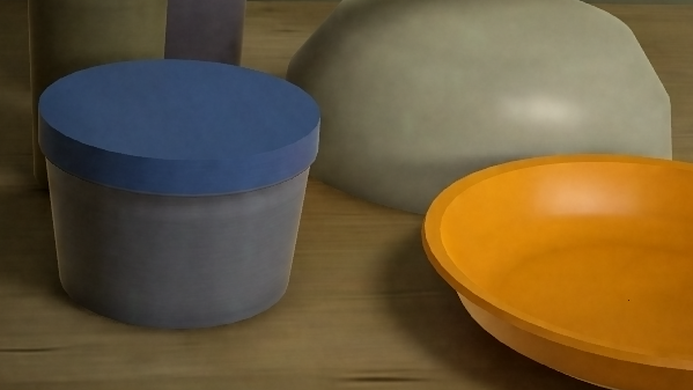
Say the depth of the orange bowl @ [513, 240].
Roughly 70.3 centimeters
Say the depth of pixel [589, 14].
Roughly 80.0 centimeters
Say the depth of the tub @ [183, 247].
Roughly 61.7 centimeters
Say the depth of pixel [692, 164].
Roughly 73.2 centimeters
Say the depth of pixel [200, 176].
Roughly 60.2 centimeters
Say the depth of pixel [259, 140].
Roughly 62.0 centimeters
What depth does the camera see pixel [32, 154] at?
Roughly 77.6 centimeters
How far from the camera would you say pixel [356, 133] is?
Roughly 75.1 centimeters
